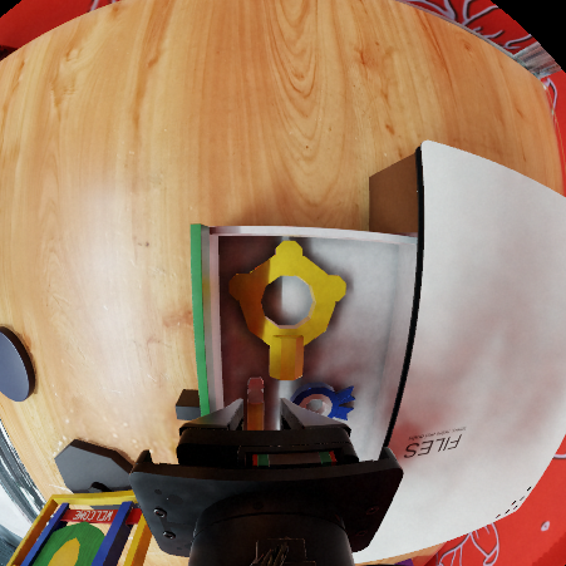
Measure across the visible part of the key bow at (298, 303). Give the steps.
Actual size ≈ 6.2 cm
Edges: (255, 335), (338, 276)
Size in pixels = √((338 − 255)² + (335 − 276)²) = 102 px
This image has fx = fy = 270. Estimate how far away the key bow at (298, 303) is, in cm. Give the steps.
Distance from the camera = focal length × actual size ÷ size in pixels = 270 × 6.2 ÷ 102 = 16.4 cm
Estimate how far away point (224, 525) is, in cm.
6.8
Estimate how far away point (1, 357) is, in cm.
19.0
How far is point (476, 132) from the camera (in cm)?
14.4
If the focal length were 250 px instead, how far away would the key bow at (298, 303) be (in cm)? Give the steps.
Distance from the camera = focal length × actual size ÷ size in pixels = 250 × 6.2 ÷ 102 = 15.2 cm
